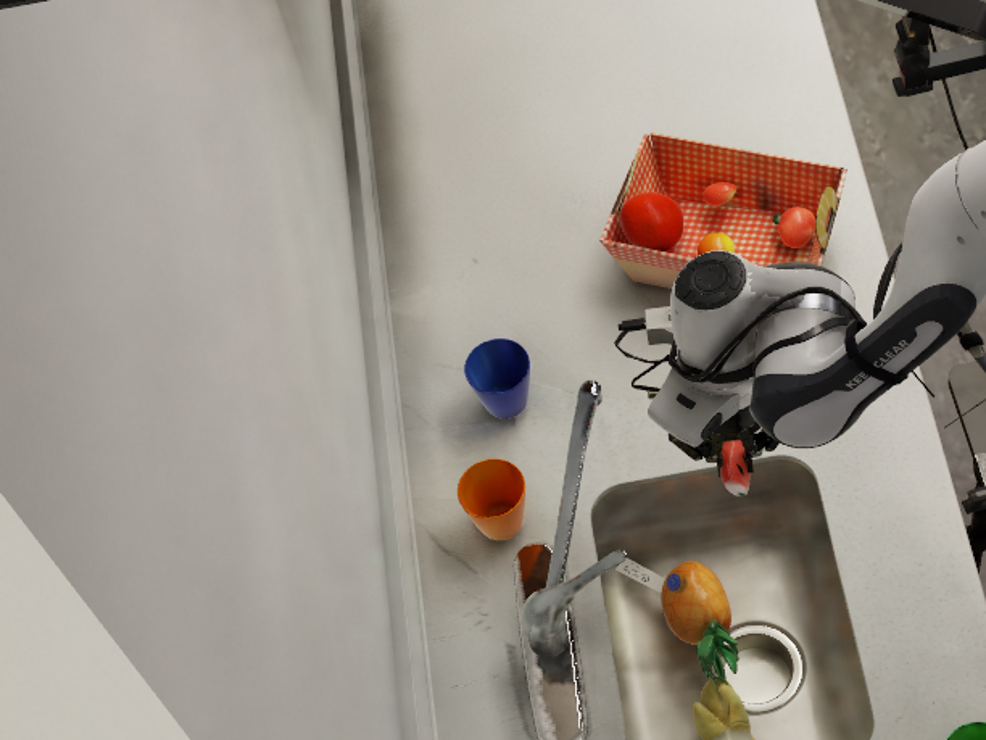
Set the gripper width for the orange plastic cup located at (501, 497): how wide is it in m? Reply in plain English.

Roughly 0.08 metres.

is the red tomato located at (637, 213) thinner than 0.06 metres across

No.

